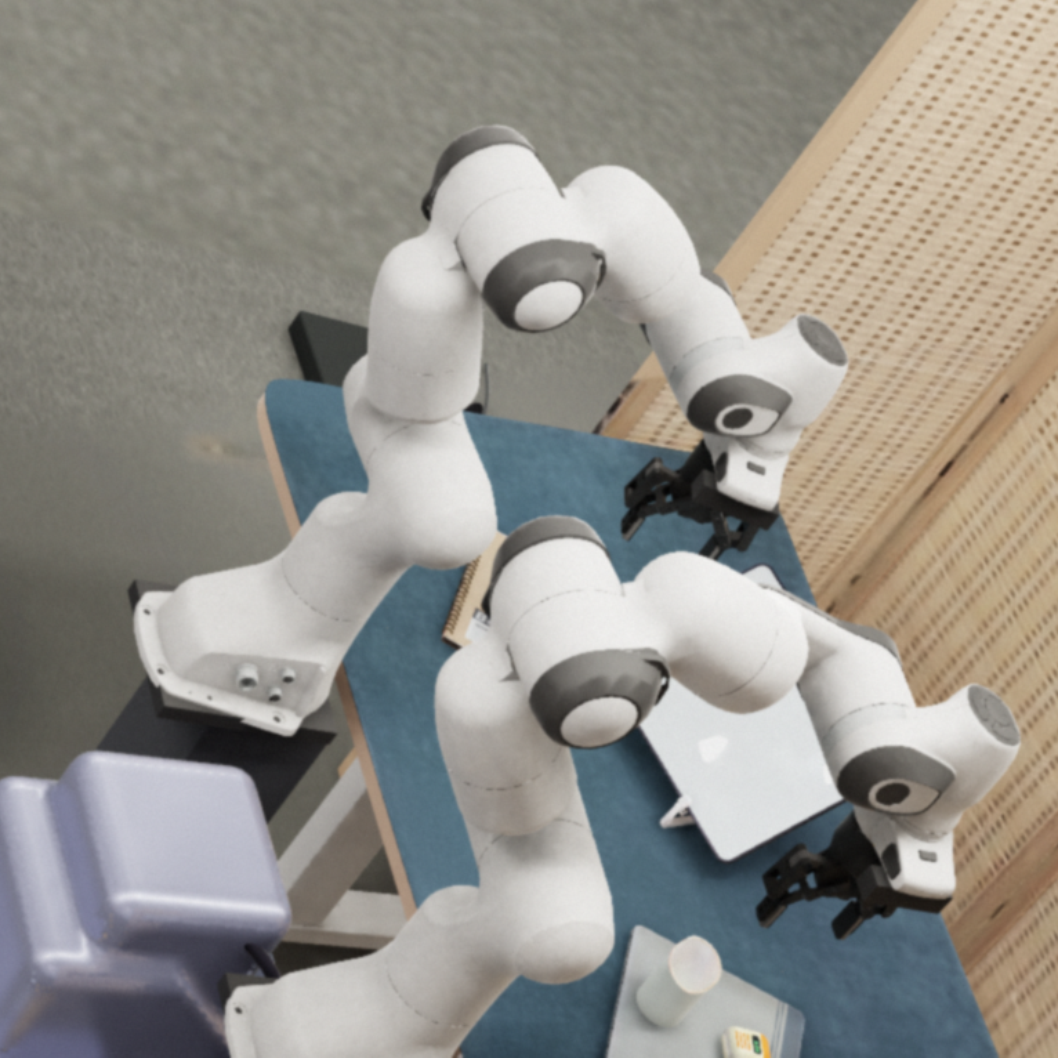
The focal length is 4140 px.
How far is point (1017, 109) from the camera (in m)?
4.774
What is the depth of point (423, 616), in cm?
452.9
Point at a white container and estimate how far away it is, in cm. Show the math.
Pixel: (692, 966)
Opposite edges: (646, 1016), (712, 947)
Size in the image = sqrt((712 - 646)**2 + (1016 - 947)**2) = 95 px
Real size ~ 9.8 cm
Depth = focal length * real size / size in the image = 4140 * 9.8 / 95 = 427.1 cm
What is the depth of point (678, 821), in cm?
450.2
